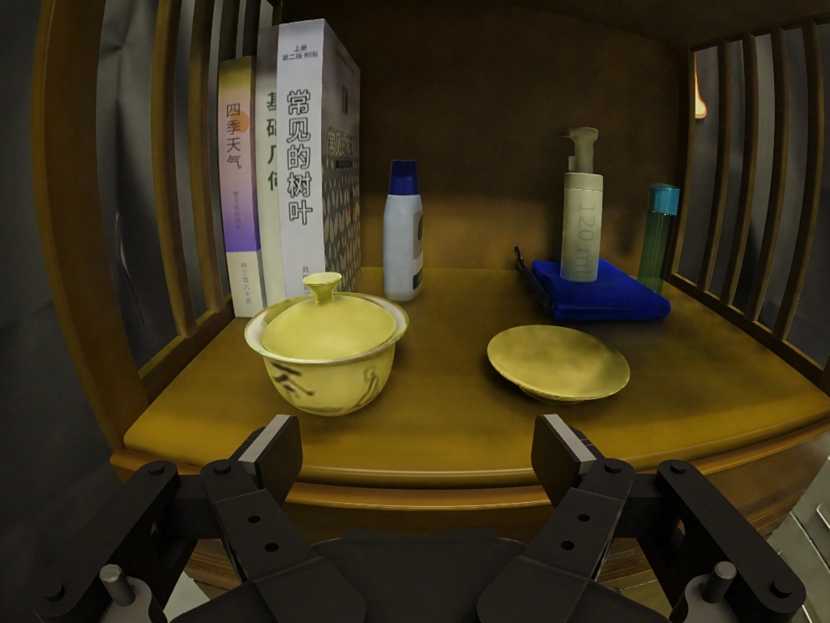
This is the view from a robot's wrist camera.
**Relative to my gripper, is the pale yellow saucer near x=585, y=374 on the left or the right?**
right

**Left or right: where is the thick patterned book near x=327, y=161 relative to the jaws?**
left

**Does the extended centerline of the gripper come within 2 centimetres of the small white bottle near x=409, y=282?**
no

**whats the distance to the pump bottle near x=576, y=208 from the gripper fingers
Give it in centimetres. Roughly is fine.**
roughly 35 centimetres

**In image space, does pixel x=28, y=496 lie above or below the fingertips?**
below

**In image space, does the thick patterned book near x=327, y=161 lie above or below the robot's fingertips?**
above

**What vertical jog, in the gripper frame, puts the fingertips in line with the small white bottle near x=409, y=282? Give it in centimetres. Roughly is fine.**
4 centimetres up

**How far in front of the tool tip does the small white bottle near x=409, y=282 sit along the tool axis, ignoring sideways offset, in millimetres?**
roughly 233 millimetres

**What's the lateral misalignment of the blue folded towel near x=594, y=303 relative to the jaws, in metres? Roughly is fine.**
0.17 metres right

